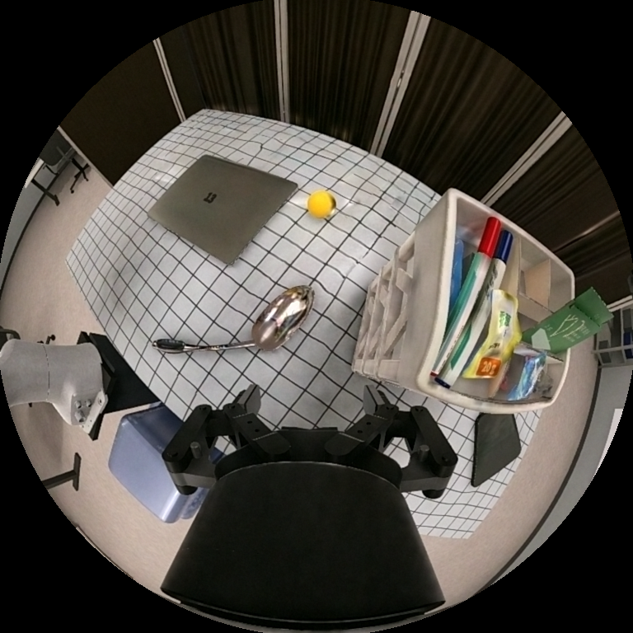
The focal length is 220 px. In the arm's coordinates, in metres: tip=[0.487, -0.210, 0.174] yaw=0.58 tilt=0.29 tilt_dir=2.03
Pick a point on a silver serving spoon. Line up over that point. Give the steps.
Silver serving spoon: pixel (288, 307)
Spot straight below the gripper: (310, 376)
Error right in the image ≈ -0.036 m
Error up in the image ≈ 0.108 m
Image right, in the arm's axes = (cos(yaw), sin(yaw)) = (cos(0.58), sin(0.58)) = (0.836, 0.548)
Image up, in the arm's axes = (-sin(yaw), cos(yaw)) = (-0.548, 0.836)
Move = error right × image right + error up × image up = -0.036 × (0.836, 0.548) + 0.108 × (-0.548, 0.836) = (-0.089, 0.071) m
Target = tip + move = (0.487, -0.210) + (-0.089, 0.071) = (0.398, -0.139) m
Distance to move = √((-0.089)² + 0.071²) = 0.114 m
Lined up before moving (within 0.02 m)? 0.114 ≥ 0.02, so no
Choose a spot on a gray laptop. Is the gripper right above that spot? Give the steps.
Gray laptop: pixel (223, 202)
Spot straight below the gripper: (310, 376)
Error right in the image ≈ -0.176 m
Error up in the image ≈ 0.324 m
Image right, in the arm's axes = (cos(yaw), sin(yaw)) = (cos(0.58), sin(0.58)) = (0.836, 0.548)
Image up, in the arm's axes = (-sin(yaw), cos(yaw)) = (-0.548, 0.836)
Move = error right × image right + error up × image up = -0.176 × (0.836, 0.548) + 0.324 × (-0.548, 0.836) = (-0.325, 0.174) m
Target = tip + move = (0.487, -0.210) + (-0.325, 0.174) = (0.162, -0.036) m
Distance to move = √((-0.325)² + 0.174²) = 0.369 m
Lined up (within 0.02 m)? 0.369 ≥ 0.02, so no
